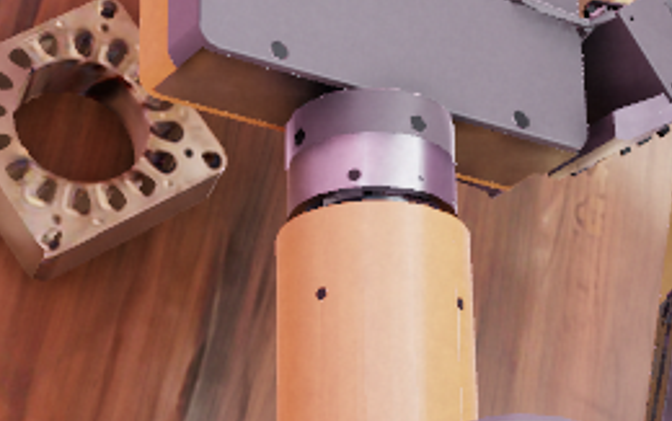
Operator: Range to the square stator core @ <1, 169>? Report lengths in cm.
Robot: ~66.8 centimeters
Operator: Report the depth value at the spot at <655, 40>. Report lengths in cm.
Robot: ~60.1 centimeters
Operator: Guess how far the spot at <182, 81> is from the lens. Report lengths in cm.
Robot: ~54.3 centimeters
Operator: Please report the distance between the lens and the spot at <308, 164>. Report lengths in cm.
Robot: ~54.6 centimeters
